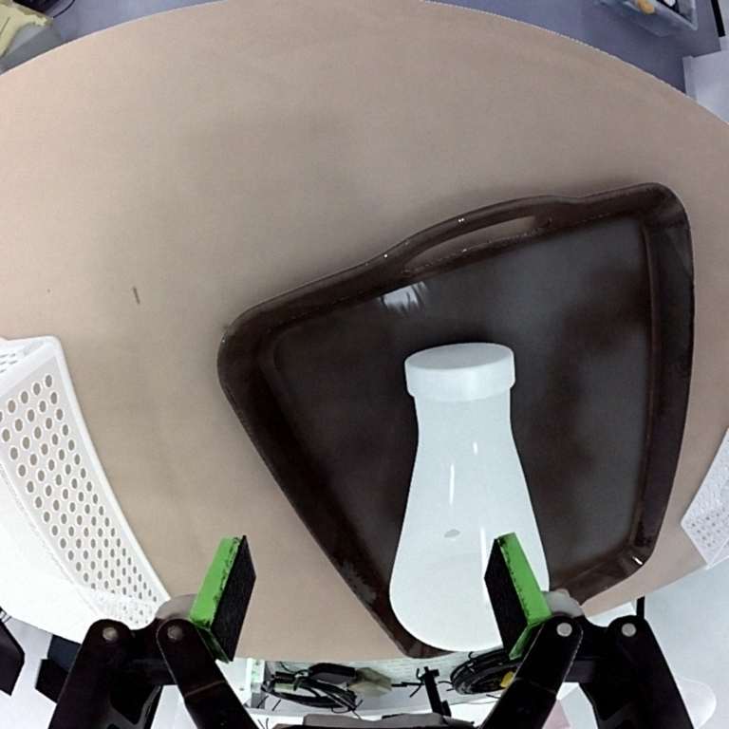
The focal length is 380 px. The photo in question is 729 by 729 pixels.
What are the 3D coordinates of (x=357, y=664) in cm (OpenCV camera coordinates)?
(-1.6, 65.5, 63.9)

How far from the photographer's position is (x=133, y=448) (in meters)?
0.220

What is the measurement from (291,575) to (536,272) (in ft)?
0.947

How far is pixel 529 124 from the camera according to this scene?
0.532 ft

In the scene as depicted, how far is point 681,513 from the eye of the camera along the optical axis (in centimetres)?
31.2

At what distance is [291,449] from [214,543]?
0.419 ft

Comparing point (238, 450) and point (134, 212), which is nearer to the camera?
point (134, 212)

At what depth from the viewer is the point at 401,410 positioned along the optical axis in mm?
216

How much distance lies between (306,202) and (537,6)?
4.522 feet

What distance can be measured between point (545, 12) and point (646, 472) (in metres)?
1.397

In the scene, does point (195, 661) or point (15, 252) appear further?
point (15, 252)

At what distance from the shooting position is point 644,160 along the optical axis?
16.9 centimetres

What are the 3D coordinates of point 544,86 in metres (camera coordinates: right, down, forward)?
(0.100, -0.154, 0.153)

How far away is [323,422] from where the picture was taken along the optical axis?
0.216 meters

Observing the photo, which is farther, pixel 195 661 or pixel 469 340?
pixel 469 340

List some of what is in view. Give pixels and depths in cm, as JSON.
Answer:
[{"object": "white plastic basket", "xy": [29, 551], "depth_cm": 16.2}, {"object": "power brick", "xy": [373, 682], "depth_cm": 61.9}]

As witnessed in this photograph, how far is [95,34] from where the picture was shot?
11.7cm

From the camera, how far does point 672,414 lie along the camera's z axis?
8.75 inches
